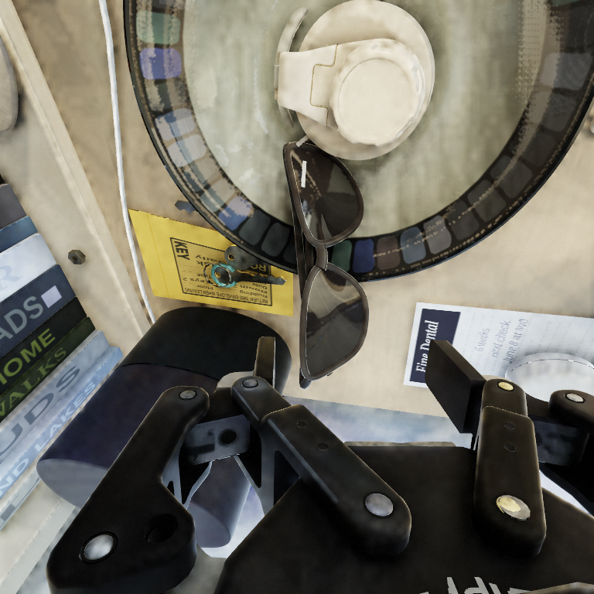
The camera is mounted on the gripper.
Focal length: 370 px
Along the viewing direction, how far away is the sunglasses seen at x=339, y=202? -> around 0.209 m
What's the camera's distance to the point at x=279, y=482? -> around 0.096 m
the camera and the point at x=585, y=52 more than 0.07 m apart? Return a boolean. -> true
Hey, which is nearer the camera, the point at x=381, y=486 or the point at x=151, y=226? -> the point at x=381, y=486
Between the point at x=25, y=470 and the point at x=104, y=508, which is at greater depth? -> the point at x=25, y=470
How distant is the point at x=454, y=463 from the sunglasses seen at x=339, y=202? -> around 0.153 m
Estimate depth: the point at x=454, y=463. -> around 0.089 m
